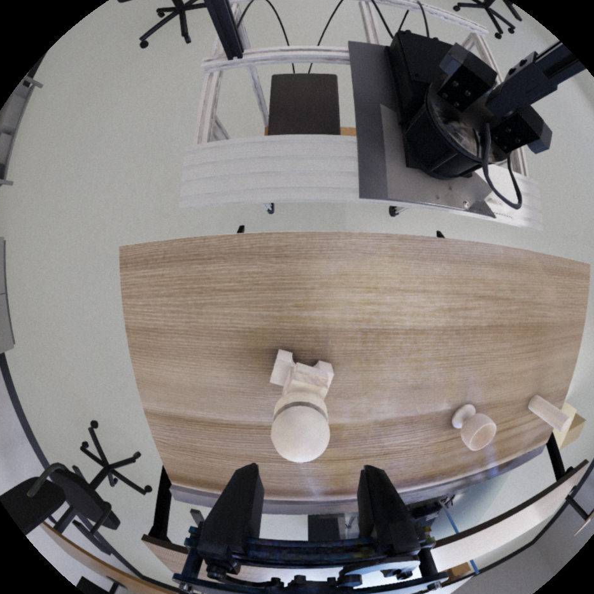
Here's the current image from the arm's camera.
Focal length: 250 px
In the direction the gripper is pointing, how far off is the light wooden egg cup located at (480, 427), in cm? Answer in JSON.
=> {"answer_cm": 12.0}
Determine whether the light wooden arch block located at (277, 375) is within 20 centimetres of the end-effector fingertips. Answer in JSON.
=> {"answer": true}
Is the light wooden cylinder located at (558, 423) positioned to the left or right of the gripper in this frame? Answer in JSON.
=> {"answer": "right"}
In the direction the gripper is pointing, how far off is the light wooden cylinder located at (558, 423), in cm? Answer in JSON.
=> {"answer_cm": 9.9}
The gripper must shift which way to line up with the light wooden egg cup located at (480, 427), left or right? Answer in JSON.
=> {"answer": "right"}
